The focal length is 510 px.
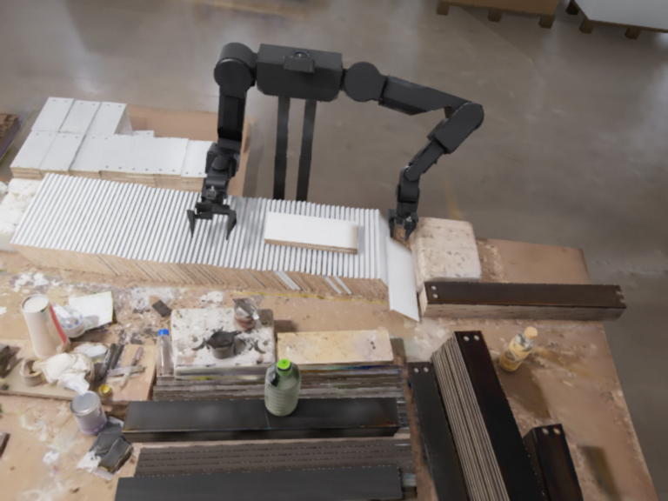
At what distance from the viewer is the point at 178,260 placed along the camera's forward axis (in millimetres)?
1570

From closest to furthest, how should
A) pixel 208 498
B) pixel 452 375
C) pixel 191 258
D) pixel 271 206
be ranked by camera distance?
pixel 208 498, pixel 452 375, pixel 191 258, pixel 271 206

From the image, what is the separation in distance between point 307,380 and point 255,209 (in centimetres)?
63.1

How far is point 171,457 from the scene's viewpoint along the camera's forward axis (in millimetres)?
1221

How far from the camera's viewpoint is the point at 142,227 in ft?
5.349

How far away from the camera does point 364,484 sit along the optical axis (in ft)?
3.982

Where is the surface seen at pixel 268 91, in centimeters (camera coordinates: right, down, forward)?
(-20.8, -50.2, 162.4)

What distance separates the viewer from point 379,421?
125.7 centimetres

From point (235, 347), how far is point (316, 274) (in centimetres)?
35.2

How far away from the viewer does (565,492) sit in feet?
3.798

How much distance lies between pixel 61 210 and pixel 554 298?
63.35 inches

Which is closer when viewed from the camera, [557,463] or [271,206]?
[557,463]

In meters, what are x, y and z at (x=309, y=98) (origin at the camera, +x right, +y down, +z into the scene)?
(-0.079, -0.485, 1.640)

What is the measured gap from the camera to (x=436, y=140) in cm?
167.3

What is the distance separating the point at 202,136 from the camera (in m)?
3.247

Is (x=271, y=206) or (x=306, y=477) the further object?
(x=271, y=206)

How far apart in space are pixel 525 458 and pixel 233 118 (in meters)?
1.311
